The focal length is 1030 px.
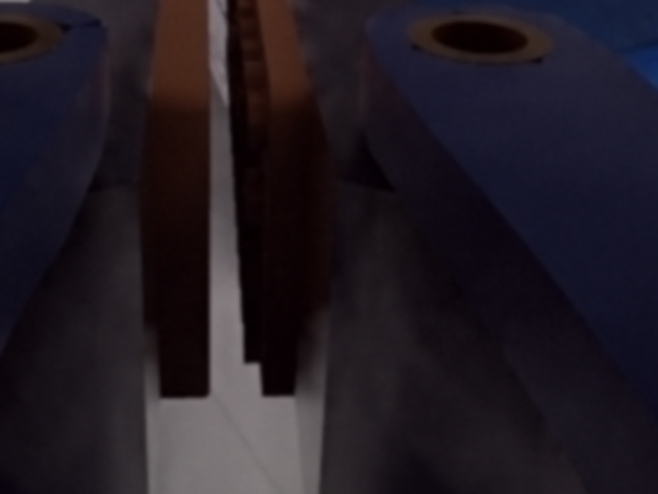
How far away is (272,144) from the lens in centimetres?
5.3

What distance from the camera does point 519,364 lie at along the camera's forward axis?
0.030 metres

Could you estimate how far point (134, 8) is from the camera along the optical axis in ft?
0.192

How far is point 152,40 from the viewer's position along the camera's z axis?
0.055 meters

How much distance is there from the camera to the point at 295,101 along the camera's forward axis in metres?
0.052

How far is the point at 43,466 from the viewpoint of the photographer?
46 millimetres

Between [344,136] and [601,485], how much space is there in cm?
2.2

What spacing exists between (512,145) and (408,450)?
0.019 metres

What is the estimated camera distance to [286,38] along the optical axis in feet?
0.190

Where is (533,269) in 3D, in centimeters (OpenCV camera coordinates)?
(0.6, 0.1, 2.9)

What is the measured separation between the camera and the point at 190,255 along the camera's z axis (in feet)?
0.183

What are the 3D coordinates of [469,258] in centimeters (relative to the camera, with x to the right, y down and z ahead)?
(0.4, 0.0, 3.3)

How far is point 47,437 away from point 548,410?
0.082 ft

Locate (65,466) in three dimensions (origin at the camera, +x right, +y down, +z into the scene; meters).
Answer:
(-0.012, 0.010, 0.046)

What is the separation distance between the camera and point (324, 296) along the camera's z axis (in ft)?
0.153
